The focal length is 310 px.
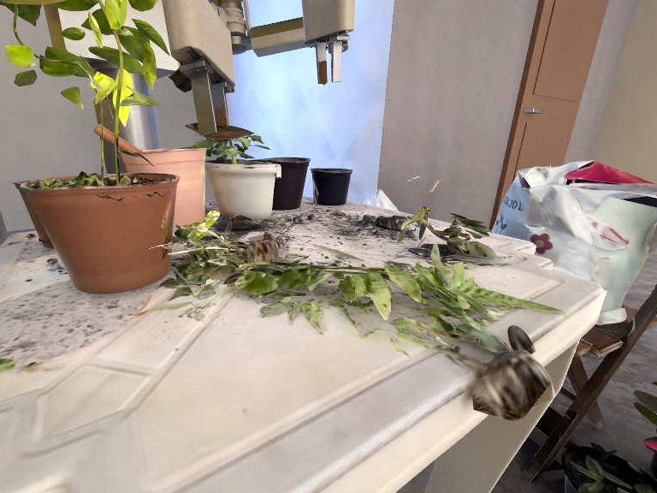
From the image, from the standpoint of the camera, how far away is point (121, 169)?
2.598ft

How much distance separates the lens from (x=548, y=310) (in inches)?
12.08

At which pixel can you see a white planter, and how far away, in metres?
(232,192), 0.560 metres

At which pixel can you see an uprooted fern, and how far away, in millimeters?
[529,389], 192 millimeters

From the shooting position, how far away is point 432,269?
0.35 meters

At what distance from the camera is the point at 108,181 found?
341 mm

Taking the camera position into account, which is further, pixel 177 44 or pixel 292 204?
pixel 292 204

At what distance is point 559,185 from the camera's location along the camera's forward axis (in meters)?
0.83

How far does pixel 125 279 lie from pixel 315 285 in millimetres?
190

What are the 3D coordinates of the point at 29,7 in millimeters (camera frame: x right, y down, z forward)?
(-321, -256, 288)

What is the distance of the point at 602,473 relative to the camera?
75.5 centimetres

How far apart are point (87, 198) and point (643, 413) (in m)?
1.19

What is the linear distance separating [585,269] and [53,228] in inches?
41.45

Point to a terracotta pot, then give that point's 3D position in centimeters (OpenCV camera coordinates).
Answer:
[109,258], at (-21.1, 1.1, 26.7)

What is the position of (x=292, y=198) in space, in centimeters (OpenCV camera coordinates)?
(-8.6, -10.7, 67.5)

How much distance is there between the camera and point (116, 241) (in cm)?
26.5

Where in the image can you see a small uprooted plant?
[485, 250]

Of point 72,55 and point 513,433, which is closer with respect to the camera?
point 72,55

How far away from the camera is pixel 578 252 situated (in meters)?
0.83

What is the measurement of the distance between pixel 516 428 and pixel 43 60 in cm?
74.4

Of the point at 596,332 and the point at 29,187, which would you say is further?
the point at 596,332
